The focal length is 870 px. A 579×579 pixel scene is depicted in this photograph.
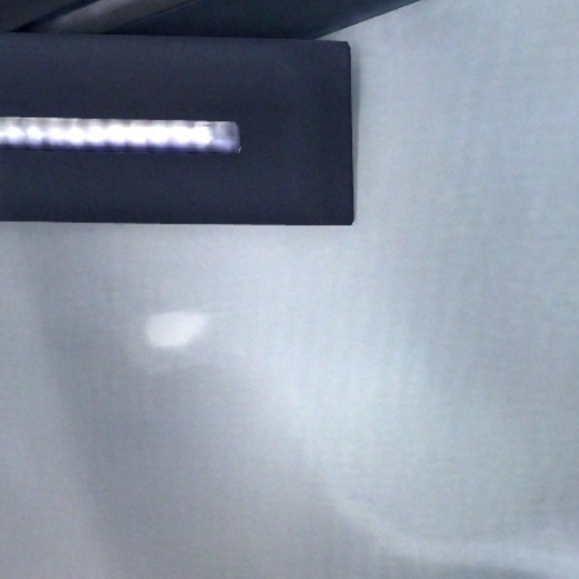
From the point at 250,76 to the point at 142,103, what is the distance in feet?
0.068

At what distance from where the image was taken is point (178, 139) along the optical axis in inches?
6.21

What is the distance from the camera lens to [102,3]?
15.3 centimetres

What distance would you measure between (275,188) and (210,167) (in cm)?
1.3

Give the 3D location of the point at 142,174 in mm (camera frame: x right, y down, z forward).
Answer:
(-28, -22, 163)

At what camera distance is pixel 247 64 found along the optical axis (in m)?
0.150

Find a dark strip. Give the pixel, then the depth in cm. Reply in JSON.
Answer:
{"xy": [154, 155], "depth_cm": 16.1}

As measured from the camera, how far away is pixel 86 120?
0.159 metres

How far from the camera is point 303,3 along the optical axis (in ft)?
0.491

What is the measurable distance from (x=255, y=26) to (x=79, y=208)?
49 mm

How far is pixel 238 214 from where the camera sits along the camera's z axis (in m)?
0.165

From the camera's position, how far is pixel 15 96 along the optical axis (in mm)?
159

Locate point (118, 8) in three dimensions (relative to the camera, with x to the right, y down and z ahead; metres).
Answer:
(-0.030, -0.050, 0.153)

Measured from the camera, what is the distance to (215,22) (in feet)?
0.501

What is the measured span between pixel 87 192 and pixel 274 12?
49 millimetres
